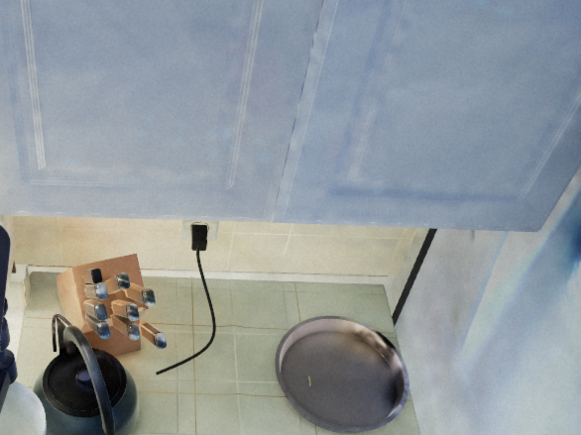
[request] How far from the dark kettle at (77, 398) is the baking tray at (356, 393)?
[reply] Approximately 1.7 feet
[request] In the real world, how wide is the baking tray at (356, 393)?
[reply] Approximately 0.8 feet
